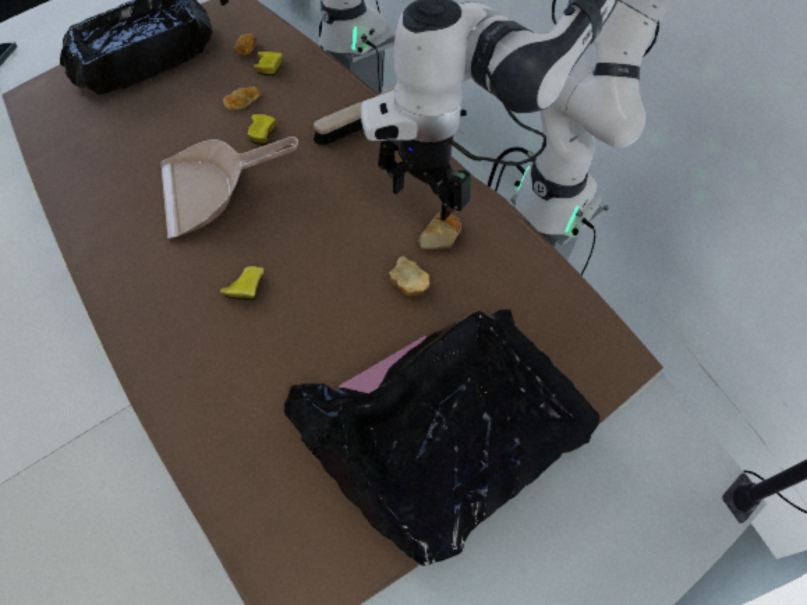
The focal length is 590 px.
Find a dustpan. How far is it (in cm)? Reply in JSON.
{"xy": [209, 186], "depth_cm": 116.0}
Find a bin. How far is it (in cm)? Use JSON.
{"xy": [423, 421], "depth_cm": 83.3}
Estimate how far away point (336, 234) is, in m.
1.087
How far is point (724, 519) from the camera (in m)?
0.788
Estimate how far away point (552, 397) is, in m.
0.804
